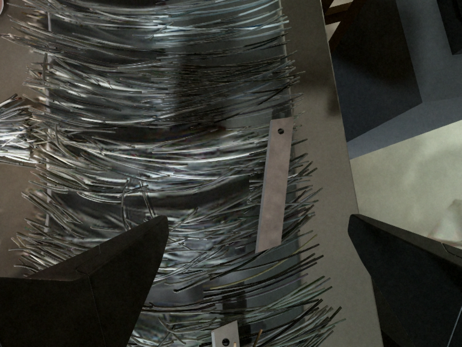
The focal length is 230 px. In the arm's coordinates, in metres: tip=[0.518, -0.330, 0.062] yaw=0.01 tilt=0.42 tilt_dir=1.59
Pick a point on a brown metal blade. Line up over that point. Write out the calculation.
Brown metal blade: pixel (281, 150)
Spot straight below the gripper: (249, 215)
Offset right in the image: about 0.025 m
Offset up in the image: about 0.051 m
Image right, in the arm's axes = (cos(yaw), sin(yaw)) = (cos(0.01), sin(0.01)) = (1.000, 0.010)
Image up, in the arm's axes = (-sin(yaw), cos(yaw)) = (-0.010, 1.000)
Move = offset right * image right + offset up * image up = 0.025 * (1.000, 0.010) + 0.051 * (-0.010, 1.000) = (0.024, 0.051) m
New position = tip + move = (0.518, -0.330) + (0.024, 0.051) = (0.542, -0.279) m
Distance to move = sqrt(0.024^2 + 0.051^2) = 0.056 m
Lined up to begin with (within 0.02 m)? 0.056 >= 0.02, so no
